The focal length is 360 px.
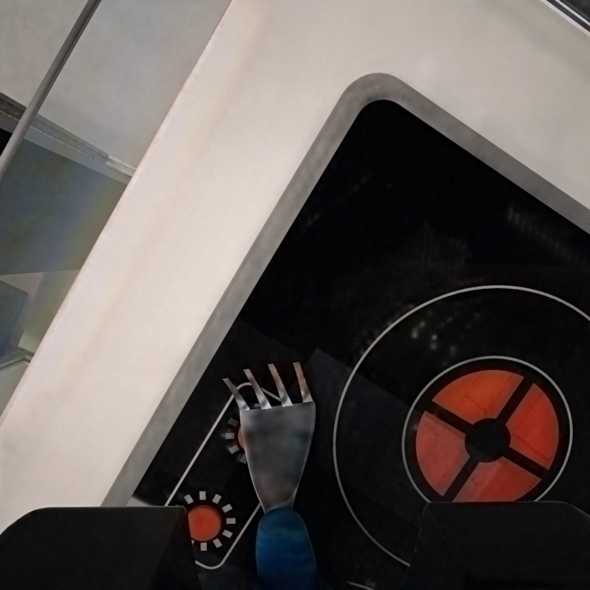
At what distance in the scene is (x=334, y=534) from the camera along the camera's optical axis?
12.9 cm

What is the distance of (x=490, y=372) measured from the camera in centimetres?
12.4

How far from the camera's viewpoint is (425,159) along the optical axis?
0.115m

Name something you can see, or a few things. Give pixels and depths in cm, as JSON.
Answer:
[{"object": "blue handled fork", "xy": [266, 439], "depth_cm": 12.0}]

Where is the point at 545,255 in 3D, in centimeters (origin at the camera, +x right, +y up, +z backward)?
(8.3, 1.3, -12.0)

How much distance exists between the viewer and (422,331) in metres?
0.122

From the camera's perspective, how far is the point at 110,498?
0.125 metres

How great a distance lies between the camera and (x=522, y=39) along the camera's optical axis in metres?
0.116

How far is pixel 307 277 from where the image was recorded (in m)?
0.119

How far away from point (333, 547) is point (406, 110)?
5.94 inches

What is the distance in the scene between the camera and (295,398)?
0.404 feet

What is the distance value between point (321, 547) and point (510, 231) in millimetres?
128

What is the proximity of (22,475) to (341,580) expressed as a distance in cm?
11.4

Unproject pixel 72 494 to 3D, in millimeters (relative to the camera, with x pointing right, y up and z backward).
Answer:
(-79, -71, -129)

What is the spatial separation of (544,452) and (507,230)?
80mm
